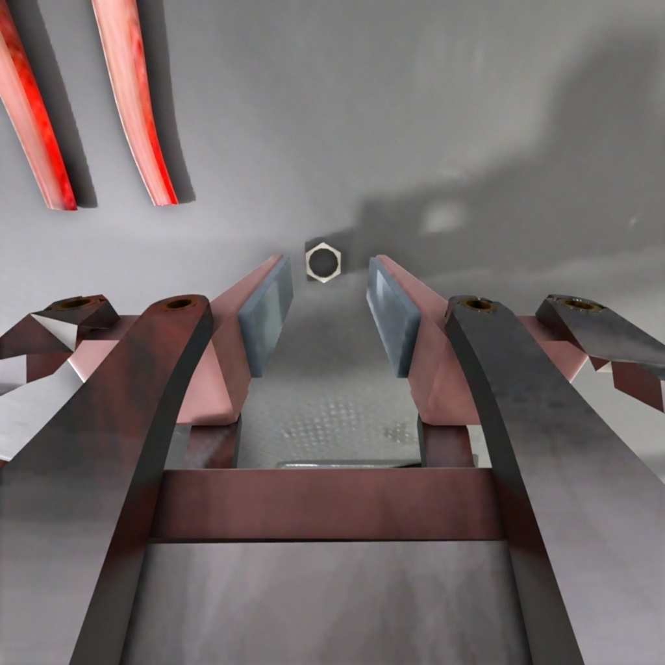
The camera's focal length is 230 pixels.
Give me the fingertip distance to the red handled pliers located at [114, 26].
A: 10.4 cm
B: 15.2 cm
A
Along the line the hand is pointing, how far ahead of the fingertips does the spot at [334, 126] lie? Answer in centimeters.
1.9 cm.
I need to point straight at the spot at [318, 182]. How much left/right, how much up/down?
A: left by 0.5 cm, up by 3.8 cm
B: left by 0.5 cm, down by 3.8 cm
A
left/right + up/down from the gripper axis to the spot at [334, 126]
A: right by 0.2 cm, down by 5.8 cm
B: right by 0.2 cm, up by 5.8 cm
B
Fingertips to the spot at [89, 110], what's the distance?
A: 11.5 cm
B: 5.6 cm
A
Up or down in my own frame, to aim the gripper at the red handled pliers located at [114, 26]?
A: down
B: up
B
